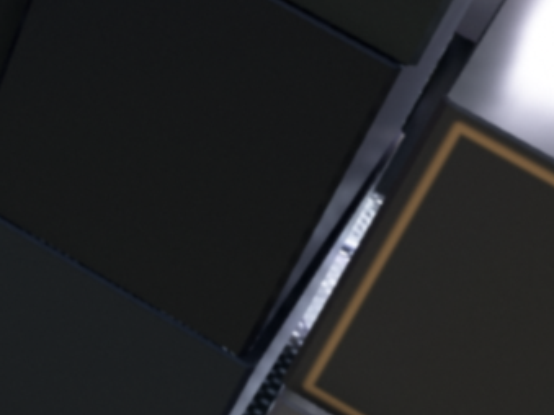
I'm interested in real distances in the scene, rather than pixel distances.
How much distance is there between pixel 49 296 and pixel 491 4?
31.1 centimetres

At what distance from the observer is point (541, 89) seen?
0.354 metres

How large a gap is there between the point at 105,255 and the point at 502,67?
11.3 cm

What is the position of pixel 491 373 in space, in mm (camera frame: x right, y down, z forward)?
(52, 40, 347)

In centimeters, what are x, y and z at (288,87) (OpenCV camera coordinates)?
(0.3, -2.8, 33.4)

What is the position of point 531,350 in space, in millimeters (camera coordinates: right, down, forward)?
(61, 34, 341)

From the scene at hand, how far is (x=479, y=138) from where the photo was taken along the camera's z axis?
0.324 meters

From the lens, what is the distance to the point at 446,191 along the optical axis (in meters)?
0.332

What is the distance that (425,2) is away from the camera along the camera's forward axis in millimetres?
317

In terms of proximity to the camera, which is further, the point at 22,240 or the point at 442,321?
the point at 22,240

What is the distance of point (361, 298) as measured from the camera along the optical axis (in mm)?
350

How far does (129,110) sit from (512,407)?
0.391ft

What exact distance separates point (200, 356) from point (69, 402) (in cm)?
4.5

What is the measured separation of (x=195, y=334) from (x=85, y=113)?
65mm

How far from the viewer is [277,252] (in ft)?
1.156

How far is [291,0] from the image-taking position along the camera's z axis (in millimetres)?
327

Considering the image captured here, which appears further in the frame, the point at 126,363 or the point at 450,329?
the point at 126,363

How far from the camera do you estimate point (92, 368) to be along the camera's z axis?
0.384m

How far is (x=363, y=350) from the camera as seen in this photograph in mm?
356

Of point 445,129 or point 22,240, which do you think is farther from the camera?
point 22,240

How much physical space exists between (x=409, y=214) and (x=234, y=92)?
0.051 metres
